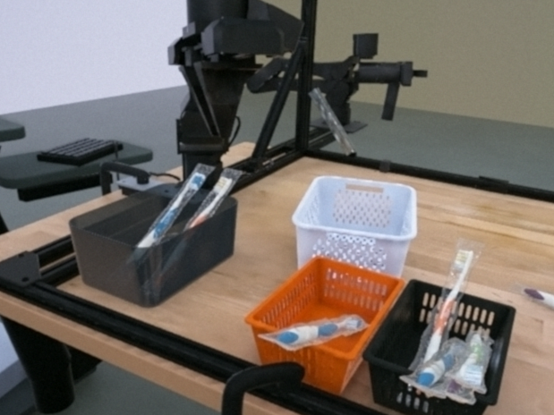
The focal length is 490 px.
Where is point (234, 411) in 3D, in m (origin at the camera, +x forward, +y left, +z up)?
(0.405, 0.036, -0.170)

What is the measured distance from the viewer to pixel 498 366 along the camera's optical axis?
401mm

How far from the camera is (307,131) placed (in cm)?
115.9

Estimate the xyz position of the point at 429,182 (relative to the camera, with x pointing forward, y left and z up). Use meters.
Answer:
(1.038, -0.325, 0.055)

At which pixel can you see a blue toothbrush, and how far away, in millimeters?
[200,174], 705 millimeters

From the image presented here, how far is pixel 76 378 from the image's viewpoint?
142.8 cm

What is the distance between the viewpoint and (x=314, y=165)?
111.4 centimetres

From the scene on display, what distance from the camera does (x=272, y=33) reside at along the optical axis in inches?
16.12

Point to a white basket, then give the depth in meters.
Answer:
[395,240], 0.560 meters

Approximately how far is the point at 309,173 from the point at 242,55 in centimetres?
65.0

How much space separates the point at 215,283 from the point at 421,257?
0.994 ft

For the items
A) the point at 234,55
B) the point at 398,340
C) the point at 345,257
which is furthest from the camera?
the point at 345,257

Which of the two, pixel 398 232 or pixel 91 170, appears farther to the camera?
pixel 91 170

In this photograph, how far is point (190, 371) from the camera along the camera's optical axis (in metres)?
0.474

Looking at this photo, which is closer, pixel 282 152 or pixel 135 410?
pixel 282 152

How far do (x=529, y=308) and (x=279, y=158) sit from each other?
2.065ft

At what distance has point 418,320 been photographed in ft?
1.753

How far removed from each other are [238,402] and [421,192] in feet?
2.231

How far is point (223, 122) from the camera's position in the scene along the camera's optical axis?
481mm
